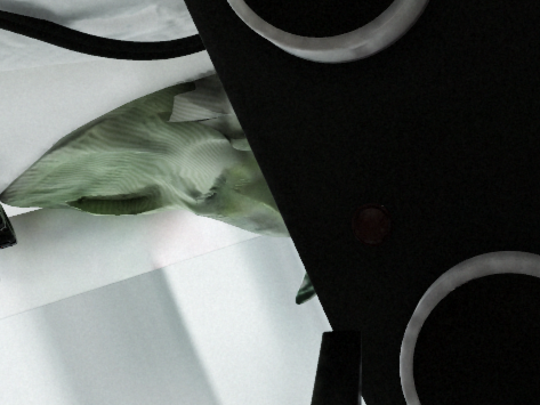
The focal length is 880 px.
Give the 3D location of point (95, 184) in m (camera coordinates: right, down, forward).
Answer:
(-0.093, -0.009, 0.491)

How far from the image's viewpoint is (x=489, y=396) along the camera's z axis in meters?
0.160

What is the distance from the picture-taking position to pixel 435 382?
162 mm

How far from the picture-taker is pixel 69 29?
0.310 metres

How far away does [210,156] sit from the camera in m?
0.451

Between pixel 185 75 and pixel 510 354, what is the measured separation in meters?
0.276

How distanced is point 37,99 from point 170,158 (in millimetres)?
92

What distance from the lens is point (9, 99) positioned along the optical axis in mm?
365

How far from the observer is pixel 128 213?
1.665 ft

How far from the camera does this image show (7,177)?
1.485 ft

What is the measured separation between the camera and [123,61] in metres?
0.368

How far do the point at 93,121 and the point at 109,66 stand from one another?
2.20 inches

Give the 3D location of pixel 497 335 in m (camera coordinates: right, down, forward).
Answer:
(0.042, 0.025, 0.159)

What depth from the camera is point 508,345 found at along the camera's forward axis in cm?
15.8

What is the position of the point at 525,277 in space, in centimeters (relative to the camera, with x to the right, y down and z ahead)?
(4.7, 1.4, 15.7)
